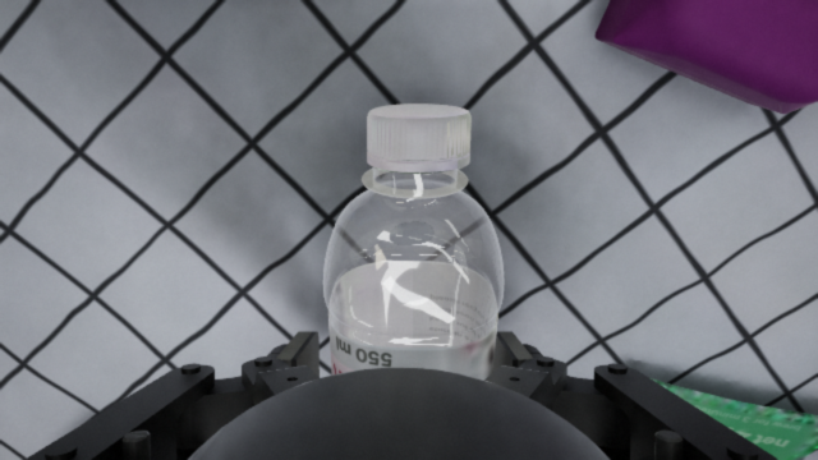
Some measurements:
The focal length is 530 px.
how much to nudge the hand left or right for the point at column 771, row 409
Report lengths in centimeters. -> 15.2 cm to the right
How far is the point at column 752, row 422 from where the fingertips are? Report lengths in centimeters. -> 15.4 cm
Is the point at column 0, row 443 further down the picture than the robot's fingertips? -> Yes
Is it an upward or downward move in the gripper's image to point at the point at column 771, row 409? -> Down
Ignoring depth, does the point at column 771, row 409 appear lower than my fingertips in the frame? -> Yes
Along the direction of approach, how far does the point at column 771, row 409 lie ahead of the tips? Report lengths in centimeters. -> 2.5 cm
